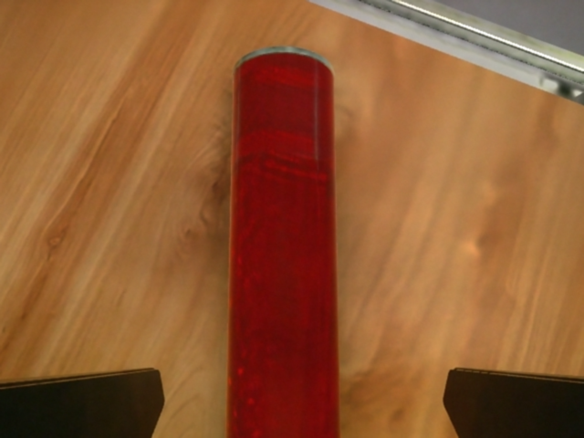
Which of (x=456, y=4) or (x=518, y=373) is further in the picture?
(x=456, y=4)

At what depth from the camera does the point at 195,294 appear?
0.488 ft

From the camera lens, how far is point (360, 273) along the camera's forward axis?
151mm

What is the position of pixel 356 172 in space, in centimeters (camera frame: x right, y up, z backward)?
(2.8, 2.0, -15.7)

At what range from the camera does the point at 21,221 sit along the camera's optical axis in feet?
0.498

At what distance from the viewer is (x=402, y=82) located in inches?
6.43

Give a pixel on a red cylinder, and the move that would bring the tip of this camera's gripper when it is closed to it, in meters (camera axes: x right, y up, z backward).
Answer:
[297,387], offset (-0.001, -0.008, -0.015)

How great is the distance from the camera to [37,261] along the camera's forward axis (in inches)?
5.89

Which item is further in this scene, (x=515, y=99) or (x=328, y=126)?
(x=515, y=99)

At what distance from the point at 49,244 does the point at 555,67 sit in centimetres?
29.8

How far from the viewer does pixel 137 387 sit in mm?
77

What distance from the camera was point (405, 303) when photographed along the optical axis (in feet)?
0.491

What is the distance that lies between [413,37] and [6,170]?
0.227 meters

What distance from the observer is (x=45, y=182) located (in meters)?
0.154

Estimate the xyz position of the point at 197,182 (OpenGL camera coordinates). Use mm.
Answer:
(-41, 16, -155)

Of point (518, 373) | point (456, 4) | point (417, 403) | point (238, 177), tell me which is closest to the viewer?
point (518, 373)

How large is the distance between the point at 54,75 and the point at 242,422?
166 mm

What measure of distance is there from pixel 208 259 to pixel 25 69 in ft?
0.398
